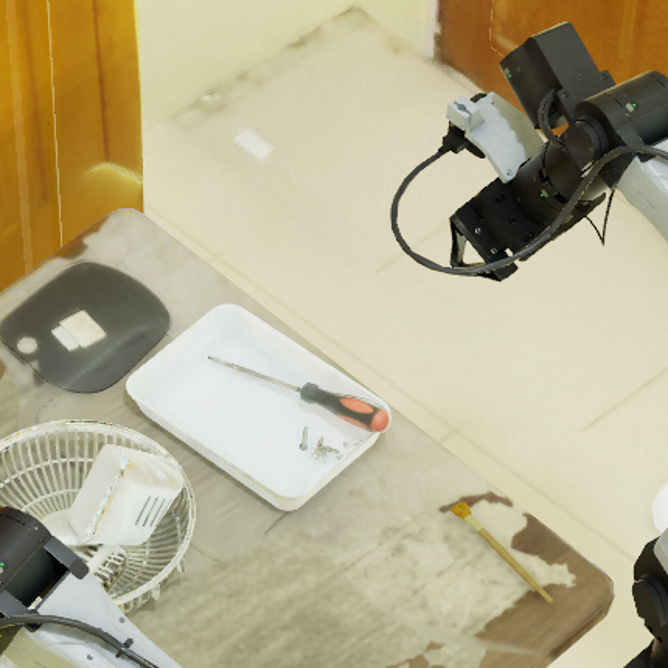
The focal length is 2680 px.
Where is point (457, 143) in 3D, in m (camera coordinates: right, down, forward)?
(0.099, -0.153, 2.151)

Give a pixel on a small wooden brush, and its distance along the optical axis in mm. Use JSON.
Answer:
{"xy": [460, 510], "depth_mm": 2426}

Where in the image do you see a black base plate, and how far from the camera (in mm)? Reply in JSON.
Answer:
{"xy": [89, 327], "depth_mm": 2569}

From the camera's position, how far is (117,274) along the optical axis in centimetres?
261.8

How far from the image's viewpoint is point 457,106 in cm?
213.5

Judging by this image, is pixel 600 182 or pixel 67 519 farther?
pixel 67 519

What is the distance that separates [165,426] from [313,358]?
0.502 feet

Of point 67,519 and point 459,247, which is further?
point 67,519

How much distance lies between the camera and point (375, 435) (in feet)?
8.08

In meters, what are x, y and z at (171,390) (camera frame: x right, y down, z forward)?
(-0.152, 0.053, 2.518)

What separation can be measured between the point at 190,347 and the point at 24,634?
89.6cm

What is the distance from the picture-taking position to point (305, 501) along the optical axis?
7.965ft

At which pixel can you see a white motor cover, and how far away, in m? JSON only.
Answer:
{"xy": [131, 501], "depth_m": 2.344}

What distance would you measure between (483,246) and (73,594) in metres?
0.59

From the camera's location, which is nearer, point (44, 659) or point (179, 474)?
point (44, 659)

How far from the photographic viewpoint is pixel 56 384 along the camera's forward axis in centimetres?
251.8

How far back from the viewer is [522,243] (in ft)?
6.99

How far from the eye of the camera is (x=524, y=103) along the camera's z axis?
2.08 metres

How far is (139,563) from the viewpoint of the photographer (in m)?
2.38

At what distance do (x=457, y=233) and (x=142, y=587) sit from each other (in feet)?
1.39
